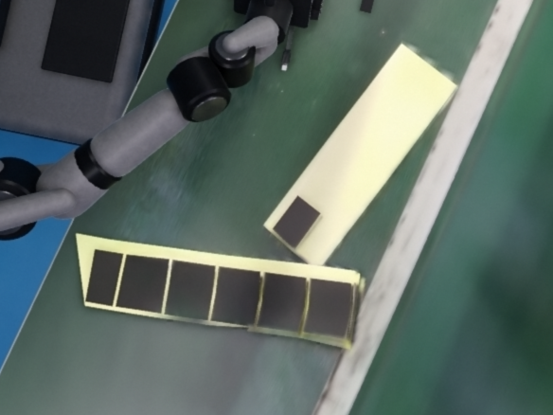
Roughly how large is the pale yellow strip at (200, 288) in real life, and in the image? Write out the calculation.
Actual size: about 37.3 cm
Endpoints: (80, 271), (355, 310)
Size in pixels = sqrt((355 - 80)^2 + (310 - 271)^2) = 278 px
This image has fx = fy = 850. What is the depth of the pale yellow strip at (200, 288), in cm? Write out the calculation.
Depth = focal length * actual size / size in pixels = 850 * 37.3 / 278 = 114.0 cm
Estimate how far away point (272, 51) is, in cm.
108.6
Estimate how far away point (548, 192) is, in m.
1.17
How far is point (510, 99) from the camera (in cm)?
117.8
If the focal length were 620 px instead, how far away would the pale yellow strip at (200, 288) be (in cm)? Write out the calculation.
Depth = focal length * actual size / size in pixels = 620 * 37.3 / 278 = 83.2 cm
